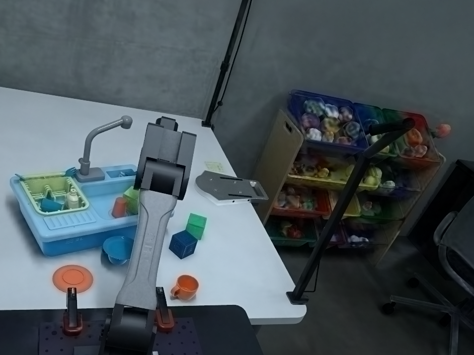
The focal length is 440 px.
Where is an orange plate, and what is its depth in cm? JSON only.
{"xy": [84, 278], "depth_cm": 110.1}
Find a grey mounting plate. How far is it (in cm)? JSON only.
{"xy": [237, 190], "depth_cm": 163.5}
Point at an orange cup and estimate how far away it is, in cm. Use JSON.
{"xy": [190, 285], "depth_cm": 117.5}
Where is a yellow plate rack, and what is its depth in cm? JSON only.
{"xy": [36, 183], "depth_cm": 121.4}
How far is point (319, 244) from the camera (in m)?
1.156
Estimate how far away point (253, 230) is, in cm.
149.2
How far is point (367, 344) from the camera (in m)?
2.149
